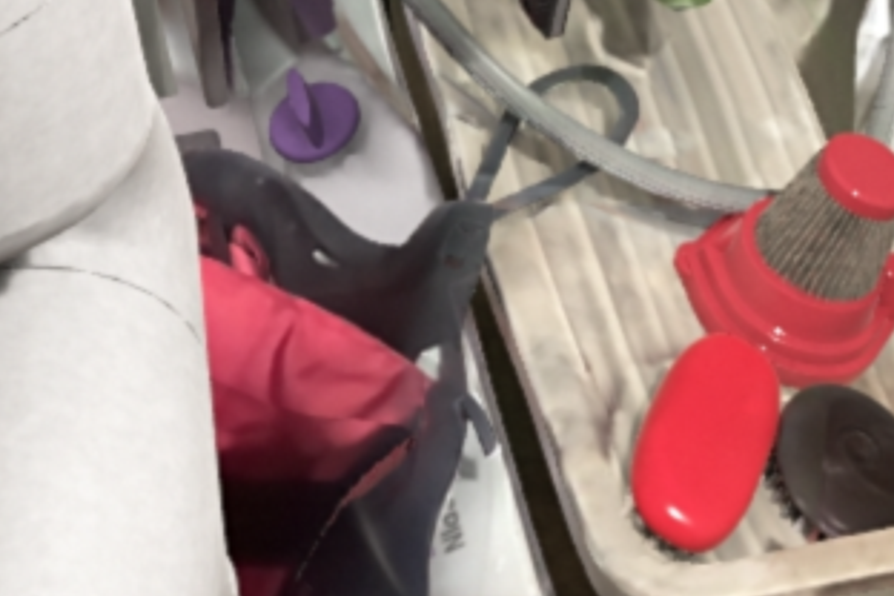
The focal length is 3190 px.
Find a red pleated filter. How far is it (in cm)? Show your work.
Location: (746, 279)
Endpoints: (769, 197), (879, 353)
Apparent size = √((879 − 769)² + (353 − 197)²) = 191 px
Real size ≈ 9.3 cm
Distance = focal length × real size / apparent size = 3190 × 9.3 / 191 = 155.3 cm
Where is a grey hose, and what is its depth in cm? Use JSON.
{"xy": [563, 124], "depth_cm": 150.1}
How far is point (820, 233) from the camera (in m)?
1.47
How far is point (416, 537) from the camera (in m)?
1.44
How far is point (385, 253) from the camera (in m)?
1.48
